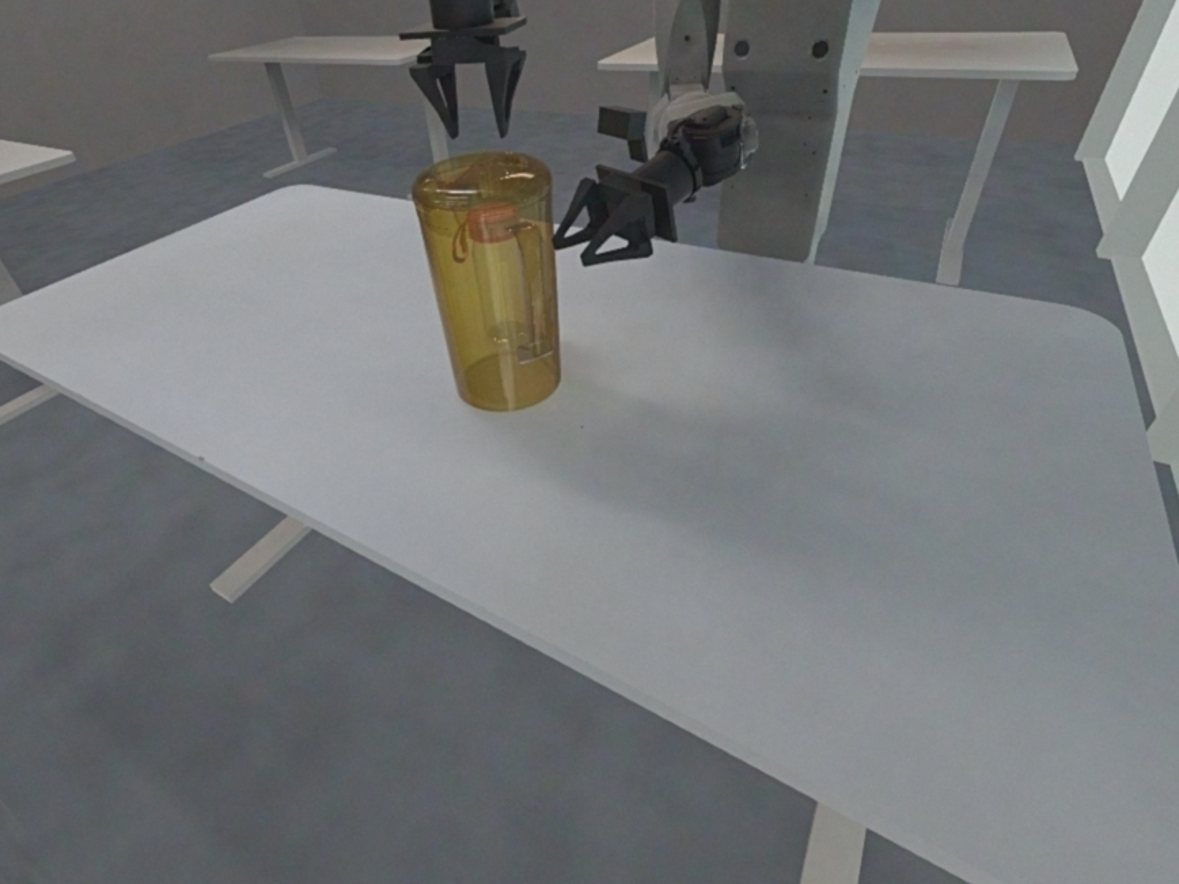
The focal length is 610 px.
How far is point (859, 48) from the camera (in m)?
1.049
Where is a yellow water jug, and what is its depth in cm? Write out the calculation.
Pixel: (495, 372)
Edges: (437, 308), (558, 294)
Size in pixels = sqrt((558 - 437)^2 + (308 - 294)^2) = 122 px
True size: about 13.9 cm
Depth = focal length * true size / size in pixels = 610 * 13.9 / 122 = 69.5 cm
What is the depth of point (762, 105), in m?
1.070
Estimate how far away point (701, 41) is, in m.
1.044
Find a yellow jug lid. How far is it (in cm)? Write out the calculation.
Pixel: (480, 186)
Edges: (411, 188), (551, 173)
Size in pixels = sqrt((551 - 411)^2 + (188 - 173)^2) = 141 px
True size: about 14.4 cm
Depth = focal length * true size / size in pixels = 610 * 14.4 / 141 = 62.3 cm
